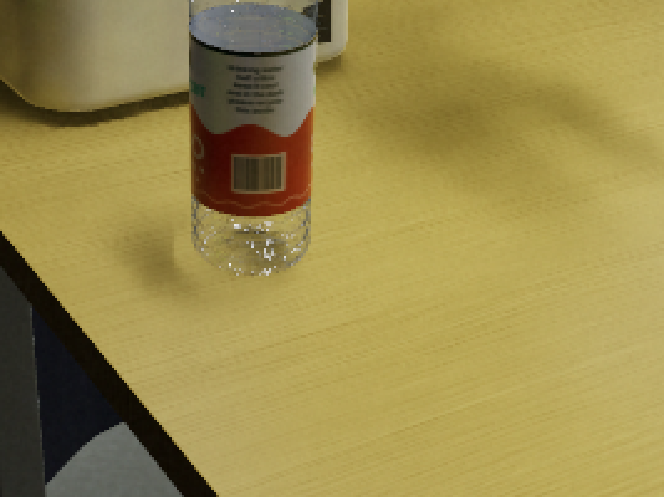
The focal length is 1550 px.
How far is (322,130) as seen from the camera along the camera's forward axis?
951 millimetres

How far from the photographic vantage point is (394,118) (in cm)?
97.0

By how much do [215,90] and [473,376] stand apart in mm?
184

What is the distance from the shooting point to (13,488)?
4.229 feet

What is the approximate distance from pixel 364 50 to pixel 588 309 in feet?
1.117

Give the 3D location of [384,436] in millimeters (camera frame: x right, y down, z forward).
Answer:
(23, 83, 685)

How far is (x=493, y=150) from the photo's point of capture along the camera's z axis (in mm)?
937

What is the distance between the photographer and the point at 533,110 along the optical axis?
98.9cm

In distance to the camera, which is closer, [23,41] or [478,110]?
[23,41]

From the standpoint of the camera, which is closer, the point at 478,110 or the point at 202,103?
the point at 202,103

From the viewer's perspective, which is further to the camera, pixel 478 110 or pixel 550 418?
pixel 478 110

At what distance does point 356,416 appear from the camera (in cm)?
69.7

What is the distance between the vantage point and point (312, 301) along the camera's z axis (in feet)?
2.558

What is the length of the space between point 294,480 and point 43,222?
256 millimetres

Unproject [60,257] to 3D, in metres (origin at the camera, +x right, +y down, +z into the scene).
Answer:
(-0.139, 0.005, 0.809)

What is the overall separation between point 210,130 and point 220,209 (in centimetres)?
4.2

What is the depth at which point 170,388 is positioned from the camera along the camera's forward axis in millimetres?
711

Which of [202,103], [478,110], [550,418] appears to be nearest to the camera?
[550,418]

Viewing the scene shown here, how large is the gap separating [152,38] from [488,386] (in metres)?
0.340

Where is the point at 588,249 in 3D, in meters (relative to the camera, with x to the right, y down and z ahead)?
(0.139, 0.001, 0.836)

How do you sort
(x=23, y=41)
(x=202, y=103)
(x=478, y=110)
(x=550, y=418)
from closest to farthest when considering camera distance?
(x=550, y=418) < (x=202, y=103) < (x=23, y=41) < (x=478, y=110)

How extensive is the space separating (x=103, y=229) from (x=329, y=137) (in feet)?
0.561

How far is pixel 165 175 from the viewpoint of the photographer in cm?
89.2
